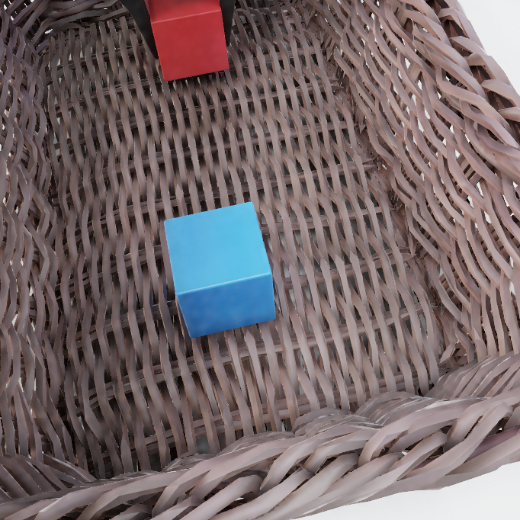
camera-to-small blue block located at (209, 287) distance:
19.3 cm
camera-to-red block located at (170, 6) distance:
26.5 cm
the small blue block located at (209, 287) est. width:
2.9 cm
